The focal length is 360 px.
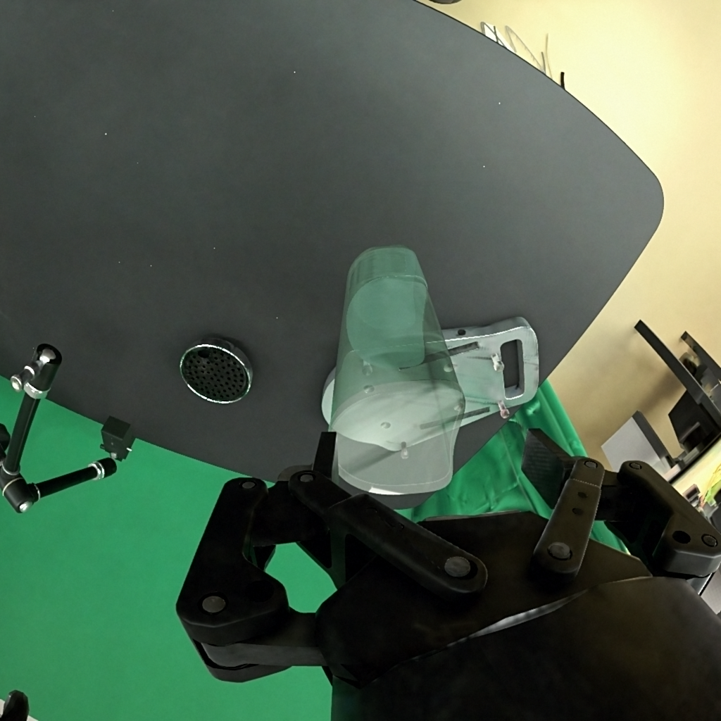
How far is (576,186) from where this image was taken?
0.29m

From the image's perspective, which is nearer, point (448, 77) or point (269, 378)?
point (448, 77)

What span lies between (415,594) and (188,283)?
1.267 ft

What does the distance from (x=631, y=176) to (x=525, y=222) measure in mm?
148

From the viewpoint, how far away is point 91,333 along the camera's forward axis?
400mm

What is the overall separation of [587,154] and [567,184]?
0.04 m

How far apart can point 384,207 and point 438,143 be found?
0.08 meters

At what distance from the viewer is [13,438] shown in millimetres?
261

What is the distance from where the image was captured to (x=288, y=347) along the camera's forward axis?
0.42 metres

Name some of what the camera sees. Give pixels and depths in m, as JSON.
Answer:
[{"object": "round drip tray grid", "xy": [204, 360], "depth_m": 0.387}, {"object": "black jointed rod", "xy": [39, 370], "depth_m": 0.238}, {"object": "round perforated dish", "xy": [236, 351], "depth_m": 0.386}, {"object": "plate", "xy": [484, 359], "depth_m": 0.401}]

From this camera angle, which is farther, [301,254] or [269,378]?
[269,378]

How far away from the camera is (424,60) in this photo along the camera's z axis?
9.00 inches

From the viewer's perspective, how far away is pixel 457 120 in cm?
26.3

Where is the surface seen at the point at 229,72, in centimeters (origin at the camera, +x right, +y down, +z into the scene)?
(-11.7, -25.5, 23.0)

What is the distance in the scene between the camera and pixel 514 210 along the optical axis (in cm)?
31.4

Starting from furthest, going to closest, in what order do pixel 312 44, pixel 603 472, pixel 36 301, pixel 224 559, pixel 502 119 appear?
pixel 36 301 > pixel 502 119 > pixel 312 44 > pixel 603 472 > pixel 224 559

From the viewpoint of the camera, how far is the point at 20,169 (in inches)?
9.74

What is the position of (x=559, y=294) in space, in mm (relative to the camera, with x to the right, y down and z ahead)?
(233, -77, 371)
